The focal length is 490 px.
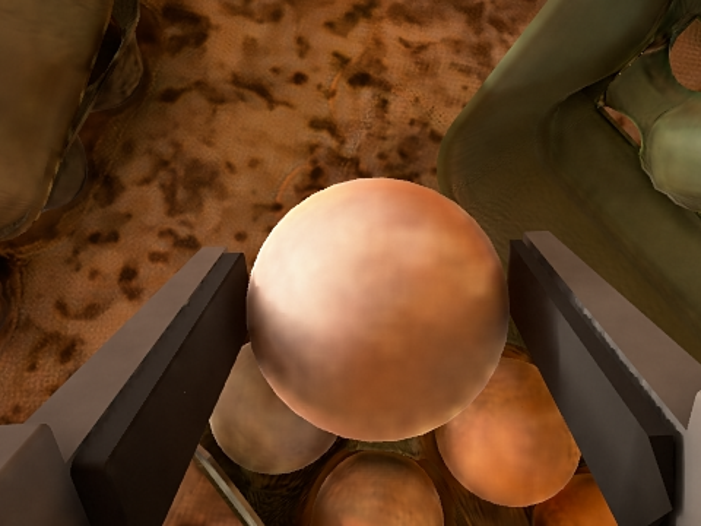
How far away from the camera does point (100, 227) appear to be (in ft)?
0.679

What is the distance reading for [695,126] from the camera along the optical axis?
0.114 meters

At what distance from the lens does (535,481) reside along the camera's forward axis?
12.2 centimetres

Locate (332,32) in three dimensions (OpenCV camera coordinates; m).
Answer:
(-0.007, -0.096, 0.206)

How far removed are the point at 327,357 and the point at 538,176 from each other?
0.126m

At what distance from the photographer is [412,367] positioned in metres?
0.061

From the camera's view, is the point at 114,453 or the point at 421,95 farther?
the point at 421,95

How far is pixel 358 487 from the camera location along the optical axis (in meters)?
0.138

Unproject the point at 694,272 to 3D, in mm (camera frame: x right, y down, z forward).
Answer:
(108, 3, 146)

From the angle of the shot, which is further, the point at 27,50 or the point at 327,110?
the point at 327,110

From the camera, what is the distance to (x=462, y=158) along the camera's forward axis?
0.151 m

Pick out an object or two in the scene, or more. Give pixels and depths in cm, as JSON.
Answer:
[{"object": "egg", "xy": [376, 287], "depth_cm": 6.0}]

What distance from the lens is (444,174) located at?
152mm

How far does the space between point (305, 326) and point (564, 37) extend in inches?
3.94

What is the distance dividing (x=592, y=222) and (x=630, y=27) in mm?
61

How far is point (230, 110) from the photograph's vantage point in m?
0.207

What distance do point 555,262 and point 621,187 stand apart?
10.4cm

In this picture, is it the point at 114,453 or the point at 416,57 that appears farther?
the point at 416,57
